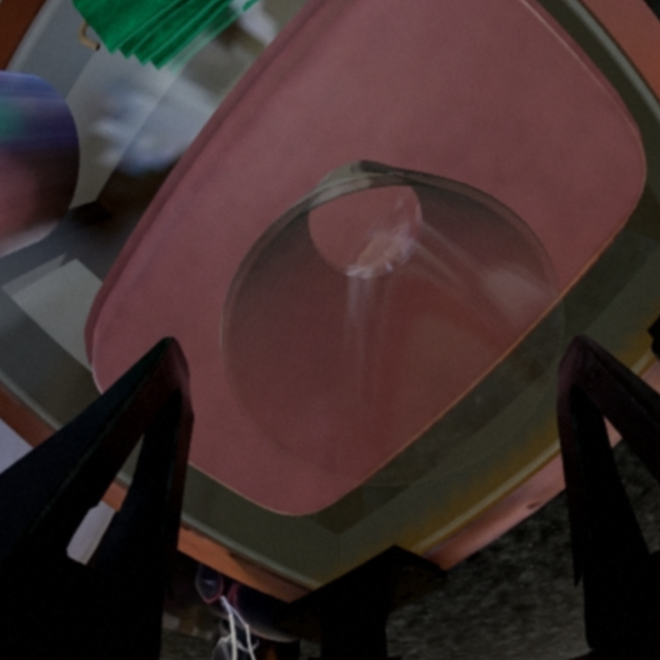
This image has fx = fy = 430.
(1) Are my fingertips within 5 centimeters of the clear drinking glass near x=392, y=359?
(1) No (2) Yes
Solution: 2
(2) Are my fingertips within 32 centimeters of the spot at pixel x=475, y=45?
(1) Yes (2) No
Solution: 1
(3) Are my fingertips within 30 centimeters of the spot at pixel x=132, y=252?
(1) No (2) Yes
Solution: 2
